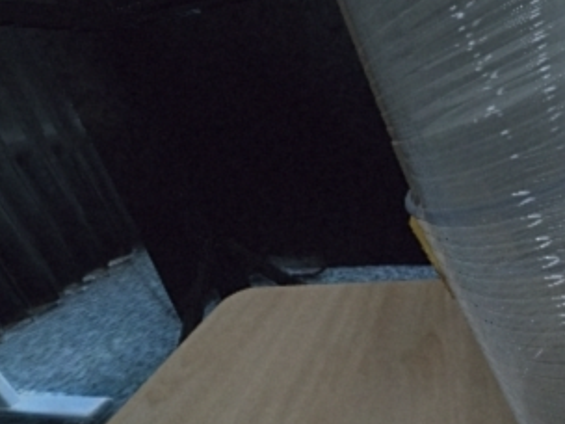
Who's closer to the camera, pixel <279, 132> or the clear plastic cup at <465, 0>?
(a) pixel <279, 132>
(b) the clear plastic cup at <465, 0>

b

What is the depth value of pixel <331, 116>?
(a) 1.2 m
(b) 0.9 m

a

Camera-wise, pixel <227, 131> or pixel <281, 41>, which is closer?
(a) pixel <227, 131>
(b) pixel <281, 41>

b

